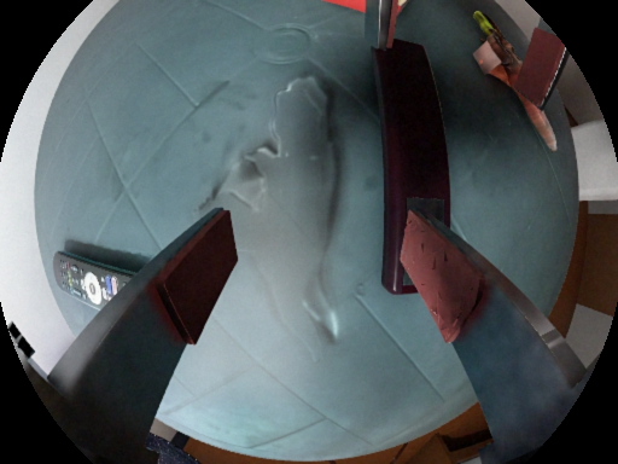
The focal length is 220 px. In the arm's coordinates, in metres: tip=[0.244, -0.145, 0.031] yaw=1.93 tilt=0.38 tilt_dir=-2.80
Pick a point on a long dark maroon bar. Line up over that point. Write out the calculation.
Long dark maroon bar: at (397, 83)
Where the gripper would land: (315, 228)
Error right in the picture ≈ 0.057 m
Error up in the picture ≈ 0.100 m
Picture right, in the arm's axes = (cos(yaw), sin(yaw)) = (cos(1.93), sin(1.93)) = (-0.352, 0.936)
Picture up, in the arm's axes = (-sin(yaw), cos(yaw)) = (-0.936, -0.352)
Move = error right × picture right + error up × picture up = 0.057 × (-0.352, 0.936) + 0.100 × (-0.936, -0.352) = (-0.114, 0.018) m
Goal = tip + move = (0.244, -0.145) + (-0.114, 0.018) = (0.130, -0.127) m
Length of the move = √((-0.114)² + 0.018²) = 0.115 m
Lined up already (within 0.02 m)? 0.115 ≥ 0.02, so no
